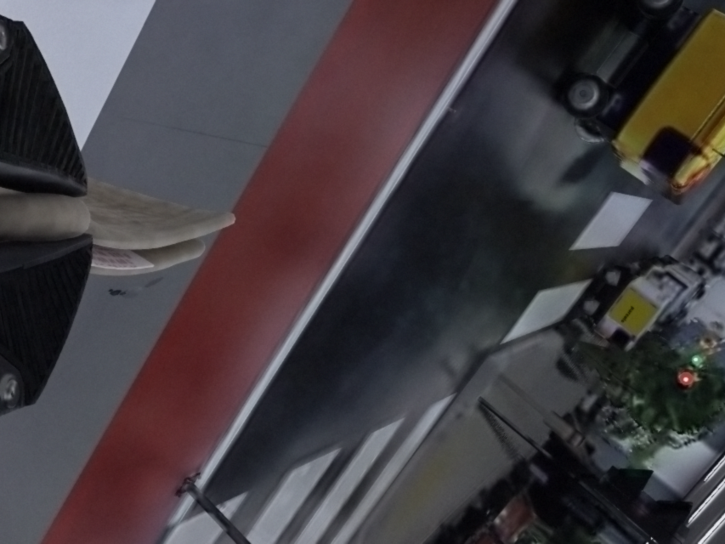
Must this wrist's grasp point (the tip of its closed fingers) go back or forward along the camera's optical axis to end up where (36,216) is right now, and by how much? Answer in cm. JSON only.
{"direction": "back", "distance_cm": 2.5}

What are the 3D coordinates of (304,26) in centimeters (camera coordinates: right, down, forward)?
(-14.2, -60.2, 208.1)

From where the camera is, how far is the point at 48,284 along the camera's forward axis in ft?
0.554

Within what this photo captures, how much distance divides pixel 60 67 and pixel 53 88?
1.232ft

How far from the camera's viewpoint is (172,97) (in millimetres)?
1872

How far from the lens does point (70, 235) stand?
18.8cm

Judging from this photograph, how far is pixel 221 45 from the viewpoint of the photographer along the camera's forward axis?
188.8 cm

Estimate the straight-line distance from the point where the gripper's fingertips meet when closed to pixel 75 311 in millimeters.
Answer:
31

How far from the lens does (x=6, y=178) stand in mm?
180

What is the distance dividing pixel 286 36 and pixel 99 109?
5.105 feet

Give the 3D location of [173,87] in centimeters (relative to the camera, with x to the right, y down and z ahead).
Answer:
(-41.2, -40.4, 185.5)

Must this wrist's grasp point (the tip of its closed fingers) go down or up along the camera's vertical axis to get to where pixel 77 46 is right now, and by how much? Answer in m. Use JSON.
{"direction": "up", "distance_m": 0.124}

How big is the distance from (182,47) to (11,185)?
169.8 centimetres

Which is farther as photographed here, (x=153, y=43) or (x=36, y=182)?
(x=153, y=43)

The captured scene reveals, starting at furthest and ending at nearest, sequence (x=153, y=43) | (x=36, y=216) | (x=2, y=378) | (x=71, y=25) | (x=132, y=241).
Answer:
(x=153, y=43)
(x=71, y=25)
(x=132, y=241)
(x=36, y=216)
(x=2, y=378)

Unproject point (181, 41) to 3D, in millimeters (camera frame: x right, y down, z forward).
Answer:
(-380, -484, 1782)

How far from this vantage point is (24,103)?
159 mm

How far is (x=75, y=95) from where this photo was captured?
0.542 metres

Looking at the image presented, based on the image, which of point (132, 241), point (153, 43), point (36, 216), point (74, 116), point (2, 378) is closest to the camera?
point (2, 378)

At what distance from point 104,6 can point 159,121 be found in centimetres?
141.9

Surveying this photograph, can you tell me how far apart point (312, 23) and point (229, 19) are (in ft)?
0.994

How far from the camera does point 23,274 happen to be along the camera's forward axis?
158 millimetres

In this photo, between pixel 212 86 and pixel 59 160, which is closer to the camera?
pixel 59 160

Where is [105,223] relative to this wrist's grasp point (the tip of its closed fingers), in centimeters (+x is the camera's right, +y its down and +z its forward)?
(-0.2, 0.0, 3.8)

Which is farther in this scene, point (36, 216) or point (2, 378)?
point (36, 216)

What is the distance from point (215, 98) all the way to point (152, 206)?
1.775 meters

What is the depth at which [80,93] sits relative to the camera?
544mm
